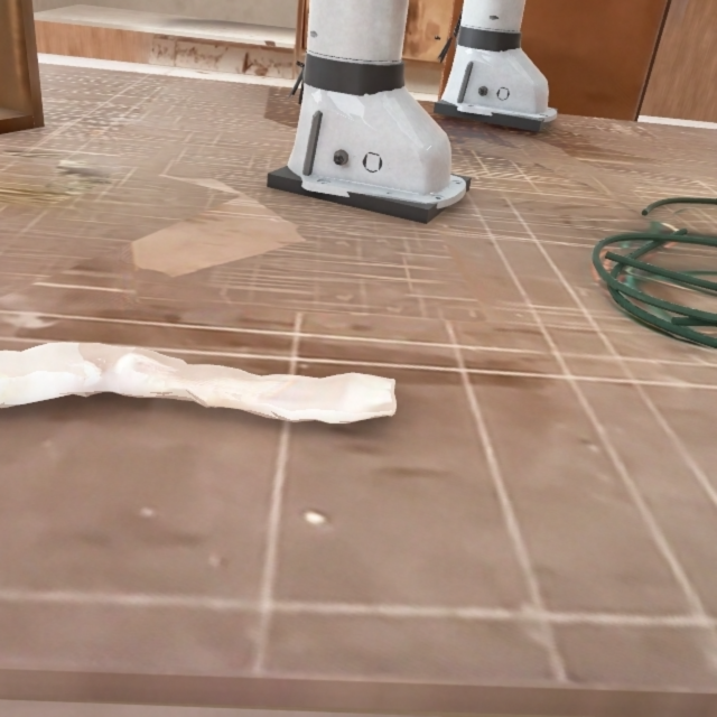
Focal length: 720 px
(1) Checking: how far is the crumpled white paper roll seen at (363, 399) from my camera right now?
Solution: It's about 42.6 centimetres away.
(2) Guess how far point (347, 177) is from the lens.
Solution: Around 83.1 centimetres.
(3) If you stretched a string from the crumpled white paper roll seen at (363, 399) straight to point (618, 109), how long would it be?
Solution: Roughly 172.1 centimetres.
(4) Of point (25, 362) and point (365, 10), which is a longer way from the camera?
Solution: Point (365, 10) is the more distant one.
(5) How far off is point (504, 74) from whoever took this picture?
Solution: It's about 130.1 centimetres away.
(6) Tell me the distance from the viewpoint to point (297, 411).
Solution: Close to 42.0 centimetres.
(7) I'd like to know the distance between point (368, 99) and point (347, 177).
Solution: ~8.9 centimetres
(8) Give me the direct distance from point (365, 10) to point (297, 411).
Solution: Roughly 52.8 centimetres.
